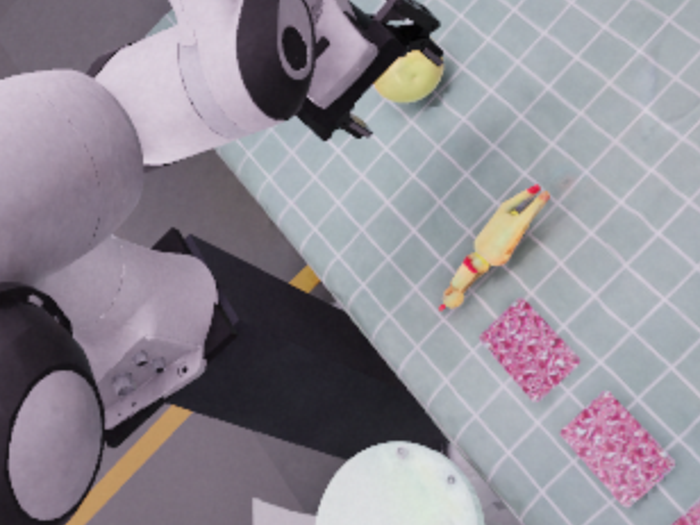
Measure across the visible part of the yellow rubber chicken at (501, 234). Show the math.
True span ≈ 14.0 cm
Opposite edges: (452, 308), (535, 184)
Span in the image = √((535 - 452)² + (308 - 184)²) = 149 px
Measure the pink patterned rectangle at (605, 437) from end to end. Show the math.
True span ≈ 8.4 cm
Opposite edges: (581, 411), (651, 486)
Span in the image = √((651 - 581)² + (486 - 411)²) = 103 px
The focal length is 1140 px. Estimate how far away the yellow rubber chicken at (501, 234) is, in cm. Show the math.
Depth = focal length × true span / span in the image = 1140 × 14.0 / 149 = 107.1 cm
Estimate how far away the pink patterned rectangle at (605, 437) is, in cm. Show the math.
Depth = focal length × true span / span in the image = 1140 × 8.4 / 103 = 93.0 cm
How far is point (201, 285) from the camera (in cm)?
126.5
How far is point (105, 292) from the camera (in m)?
1.158
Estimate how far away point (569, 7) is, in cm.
112.2
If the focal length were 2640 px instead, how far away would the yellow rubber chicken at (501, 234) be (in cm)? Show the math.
Depth = focal length × true span / span in the image = 2640 × 14.0 / 149 = 248.1 cm
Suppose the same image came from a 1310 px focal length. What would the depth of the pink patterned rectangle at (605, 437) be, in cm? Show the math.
Depth = focal length × true span / span in the image = 1310 × 8.4 / 103 = 106.8 cm
